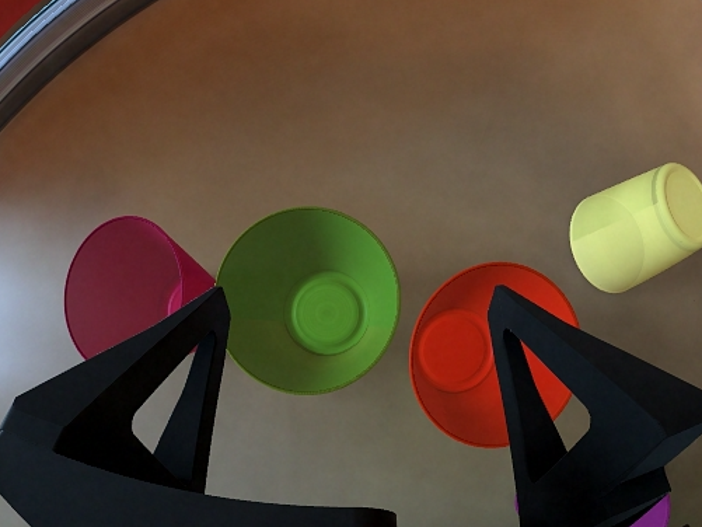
Q: What is the direct line distance between the green plastic cup at (311, 331) and the yellow plastic cup at (622, 250)? In mm, please. Return JSON.
A: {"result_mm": 201}
Q: Answer this for the image: the spot at pixel (542, 358) closer to the camera than the green plastic cup at (311, 331)? Return JSON.
A: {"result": true}
Q: Report the point-to-point distance between the spot at pixel (542, 358) and the spot at pixel (509, 402). In mm, please. Return JSON.
A: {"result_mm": 26}
Q: Tell me the distance between the camera and the yellow plastic cup at (622, 250). In mm, please. Return JSON.
A: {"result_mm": 179}
Q: I'm wondering how far the spot at pixel (559, 492) is from the spot at pixel (185, 485). In mm, please. Return JSON.
A: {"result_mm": 96}
Q: Which object lies further away from the lens, the spot at pixel (635, 429) or the spot at pixel (185, 485)? Return JSON.
A: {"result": "spot at pixel (185, 485)"}
Q: Quick check: how far is the spot at pixel (596, 345) from the spot at pixel (287, 524)? In mm, please. Return JSON.
A: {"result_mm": 71}
